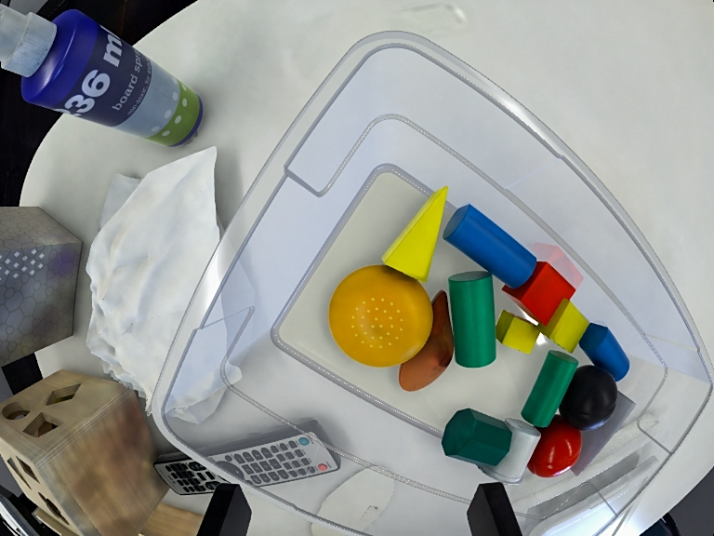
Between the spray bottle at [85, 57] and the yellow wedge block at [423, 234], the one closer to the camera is the spray bottle.
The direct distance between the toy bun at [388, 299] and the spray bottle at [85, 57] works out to 21.4 cm.
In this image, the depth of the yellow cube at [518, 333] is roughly 19.3 cm.
